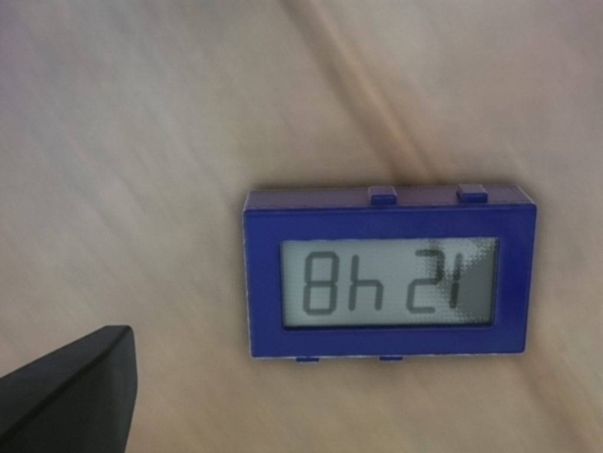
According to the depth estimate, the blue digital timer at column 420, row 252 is 146 mm from the camera.
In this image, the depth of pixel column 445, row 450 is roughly 178 mm.
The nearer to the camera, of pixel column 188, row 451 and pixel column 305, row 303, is pixel column 305, row 303.
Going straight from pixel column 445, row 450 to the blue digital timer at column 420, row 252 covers 61 mm.
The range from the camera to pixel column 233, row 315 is 167 mm.
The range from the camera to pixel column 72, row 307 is 166 mm.
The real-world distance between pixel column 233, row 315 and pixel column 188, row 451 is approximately 40 mm.
